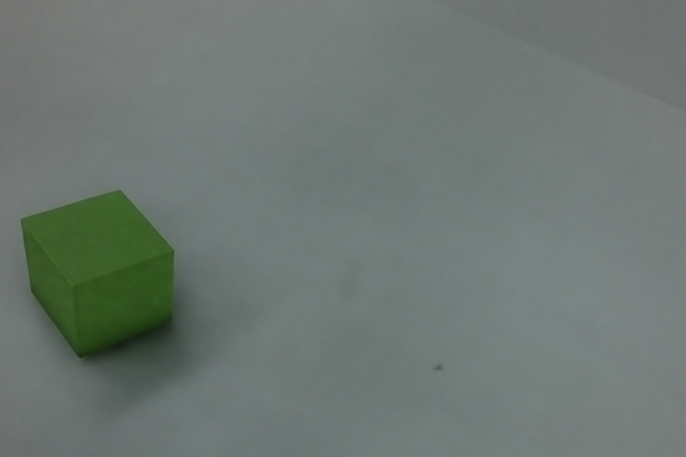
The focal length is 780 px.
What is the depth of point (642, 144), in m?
0.403
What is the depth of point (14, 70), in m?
0.353
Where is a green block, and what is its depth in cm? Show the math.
Location: (111, 284)
Edges: (74, 202), (129, 337)
Size in pixels = sqrt((129 - 74)^2 + (337 - 202)^2) = 146 px
Physical size ≈ 4.6 cm
Distance from the camera = focal length * physical size / size in pixels = 780 * 4.6 / 146 = 24.6 cm
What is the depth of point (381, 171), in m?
0.347
